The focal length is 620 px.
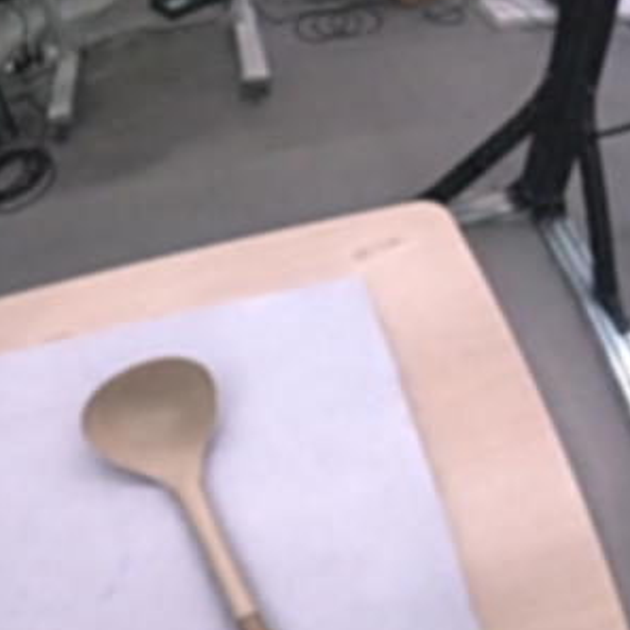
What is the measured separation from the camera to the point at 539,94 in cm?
113.6

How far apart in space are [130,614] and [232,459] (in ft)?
0.39

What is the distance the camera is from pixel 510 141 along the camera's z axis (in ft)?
3.95

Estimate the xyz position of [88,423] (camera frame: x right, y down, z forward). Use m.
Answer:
(-0.140, 0.068, 0.362)

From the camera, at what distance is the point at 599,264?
3.858ft

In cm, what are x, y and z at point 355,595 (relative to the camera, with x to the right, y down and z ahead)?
(2.7, 16.3, 33.7)

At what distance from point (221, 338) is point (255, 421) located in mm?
71

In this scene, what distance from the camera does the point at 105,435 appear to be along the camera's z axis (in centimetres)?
37.3

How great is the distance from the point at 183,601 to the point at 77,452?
128mm

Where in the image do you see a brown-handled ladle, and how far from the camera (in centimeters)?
[153, 423], 39.6 centimeters

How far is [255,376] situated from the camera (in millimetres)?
423

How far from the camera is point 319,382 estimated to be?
1.376 feet

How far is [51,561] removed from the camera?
1.139 ft

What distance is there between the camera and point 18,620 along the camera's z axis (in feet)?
1.06
